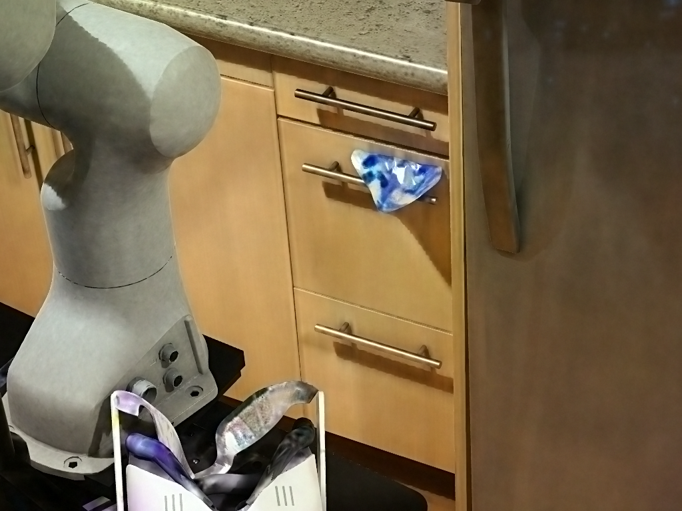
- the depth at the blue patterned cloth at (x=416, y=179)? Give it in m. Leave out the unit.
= 2.27
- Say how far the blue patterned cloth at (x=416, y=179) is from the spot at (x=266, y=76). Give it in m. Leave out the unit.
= 0.25
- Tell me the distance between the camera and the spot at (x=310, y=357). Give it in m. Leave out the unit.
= 2.62
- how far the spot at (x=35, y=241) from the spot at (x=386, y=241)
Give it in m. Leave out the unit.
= 0.69
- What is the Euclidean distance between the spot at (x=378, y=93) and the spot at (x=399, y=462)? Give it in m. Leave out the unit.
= 0.78
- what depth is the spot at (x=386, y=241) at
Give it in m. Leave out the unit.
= 2.39
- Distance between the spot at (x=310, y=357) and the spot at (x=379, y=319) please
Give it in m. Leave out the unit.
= 0.17
